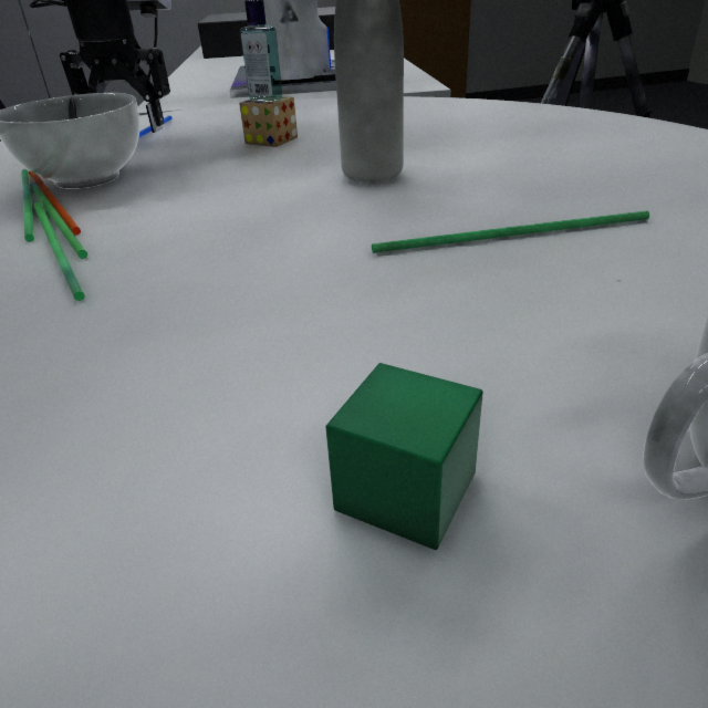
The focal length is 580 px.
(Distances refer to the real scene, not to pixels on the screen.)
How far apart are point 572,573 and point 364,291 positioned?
253mm

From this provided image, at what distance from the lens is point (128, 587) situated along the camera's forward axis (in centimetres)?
22.9

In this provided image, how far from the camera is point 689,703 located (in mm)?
185

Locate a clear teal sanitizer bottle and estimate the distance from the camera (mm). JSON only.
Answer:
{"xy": [259, 42], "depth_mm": 733}

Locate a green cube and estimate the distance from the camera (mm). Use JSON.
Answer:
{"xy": [425, 423], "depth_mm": 227}

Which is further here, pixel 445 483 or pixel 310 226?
pixel 310 226

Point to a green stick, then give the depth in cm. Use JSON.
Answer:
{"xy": [28, 201], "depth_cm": 61.5}

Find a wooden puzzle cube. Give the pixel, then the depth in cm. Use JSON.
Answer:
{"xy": [277, 127], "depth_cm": 77.4}

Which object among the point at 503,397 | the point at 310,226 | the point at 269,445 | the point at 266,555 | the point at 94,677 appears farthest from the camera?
the point at 310,226

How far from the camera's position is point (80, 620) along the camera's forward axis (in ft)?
0.718

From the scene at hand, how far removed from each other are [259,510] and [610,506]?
0.503ft

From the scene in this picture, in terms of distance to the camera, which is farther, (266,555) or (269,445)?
(269,445)

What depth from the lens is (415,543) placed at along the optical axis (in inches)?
9.46

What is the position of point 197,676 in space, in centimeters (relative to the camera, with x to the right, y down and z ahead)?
(-5.4, 11.1, 19.9)

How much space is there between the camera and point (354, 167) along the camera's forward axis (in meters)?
0.625

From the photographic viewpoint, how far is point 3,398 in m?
0.338

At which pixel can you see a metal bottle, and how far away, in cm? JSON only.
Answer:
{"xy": [367, 48], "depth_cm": 55.6}

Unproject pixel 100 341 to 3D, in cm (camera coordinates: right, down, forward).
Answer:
(-16.9, -0.8, 38.6)

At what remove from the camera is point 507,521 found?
0.247 metres

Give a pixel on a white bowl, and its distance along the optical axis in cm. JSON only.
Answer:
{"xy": [38, 128], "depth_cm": 59.2}

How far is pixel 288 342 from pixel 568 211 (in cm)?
31.7

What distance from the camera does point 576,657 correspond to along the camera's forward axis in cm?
19.8

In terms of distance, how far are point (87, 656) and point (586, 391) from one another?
0.264 m
